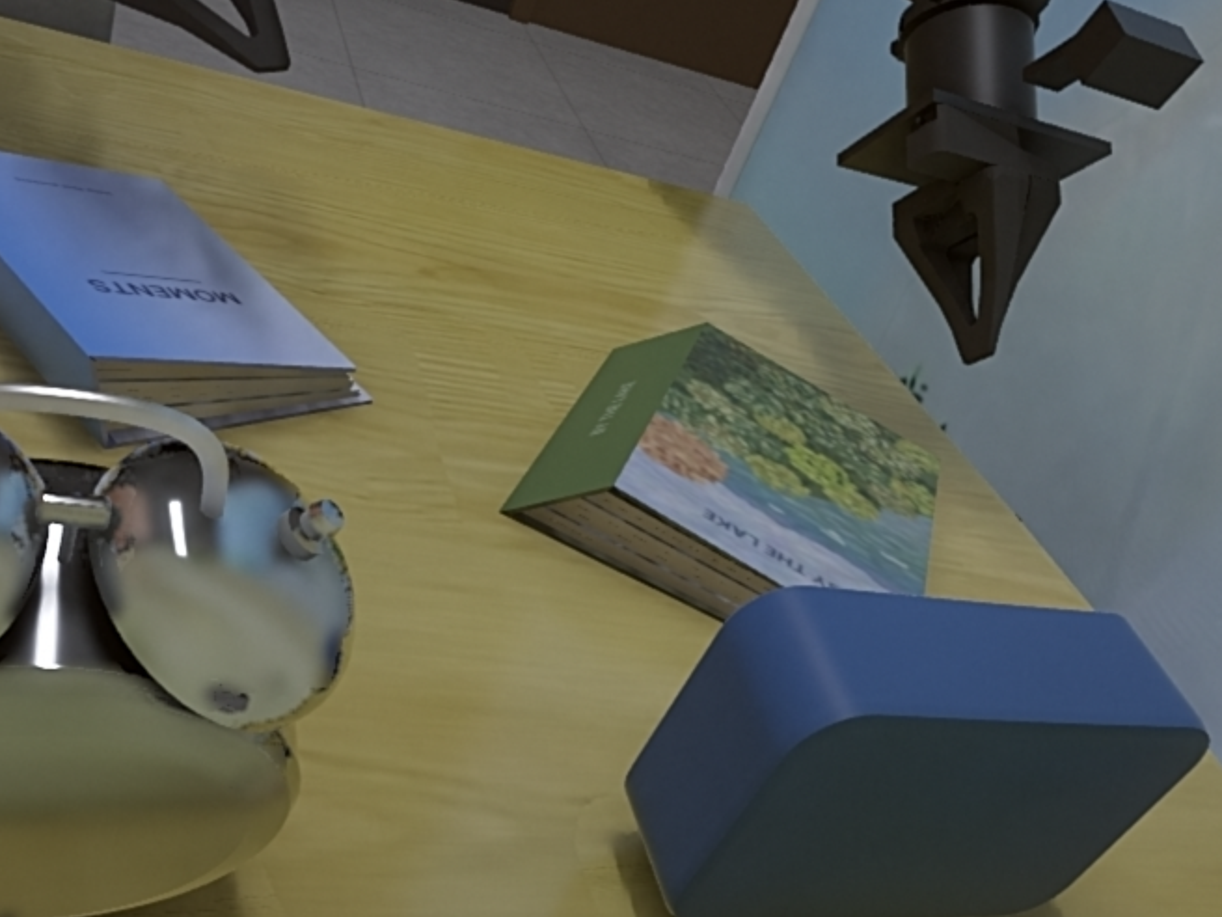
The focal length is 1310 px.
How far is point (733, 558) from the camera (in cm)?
48.1
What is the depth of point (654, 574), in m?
0.499
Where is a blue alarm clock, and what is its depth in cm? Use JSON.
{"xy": [874, 731], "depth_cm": 31.1}
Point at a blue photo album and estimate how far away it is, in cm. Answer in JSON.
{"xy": [8, 233], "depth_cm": 46.6}
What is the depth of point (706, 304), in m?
0.729
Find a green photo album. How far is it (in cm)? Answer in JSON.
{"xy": [712, 485], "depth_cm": 51.2}
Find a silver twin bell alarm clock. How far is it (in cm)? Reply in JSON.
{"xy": [60, 718], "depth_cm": 22.7}
